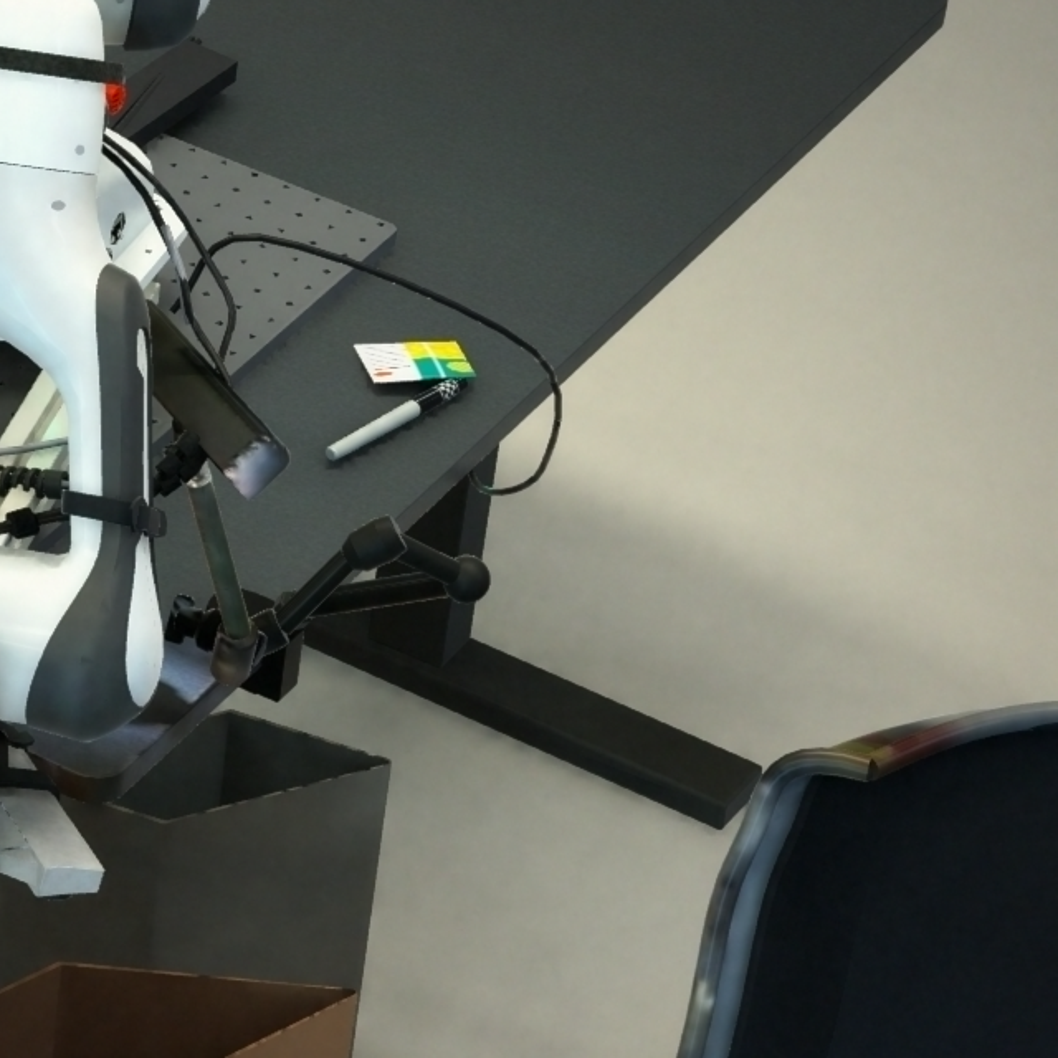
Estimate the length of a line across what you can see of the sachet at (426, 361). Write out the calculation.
True span ≈ 7.0 cm
Edges: (363, 363), (465, 360)
Span in the image = √((465 − 363)² + (363 − 360)²) = 102 px
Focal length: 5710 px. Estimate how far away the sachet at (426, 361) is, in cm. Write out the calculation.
Depth = focal length × true span ÷ span in the image = 5710 × 7.0 ÷ 102 = 391.9 cm
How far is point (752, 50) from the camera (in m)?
4.22
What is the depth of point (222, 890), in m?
4.17
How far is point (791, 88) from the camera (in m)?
4.19
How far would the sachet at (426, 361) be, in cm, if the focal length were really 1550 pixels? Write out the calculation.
Depth = focal length × true span ÷ span in the image = 1550 × 7.0 ÷ 102 = 106.4 cm
